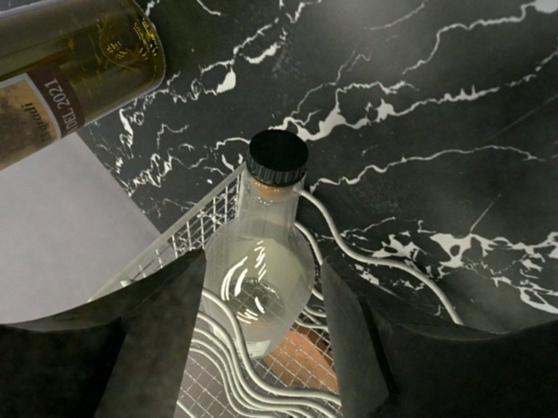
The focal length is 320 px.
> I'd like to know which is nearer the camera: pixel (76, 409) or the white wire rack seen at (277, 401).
pixel (76, 409)
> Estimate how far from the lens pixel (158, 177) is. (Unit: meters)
~0.397 m
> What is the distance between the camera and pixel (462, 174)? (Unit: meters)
~0.160 m
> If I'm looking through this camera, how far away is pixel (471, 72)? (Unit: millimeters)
~131 mm
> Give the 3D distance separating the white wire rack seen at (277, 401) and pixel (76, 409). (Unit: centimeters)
~16.1 cm
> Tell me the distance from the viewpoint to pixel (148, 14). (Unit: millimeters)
~225 mm
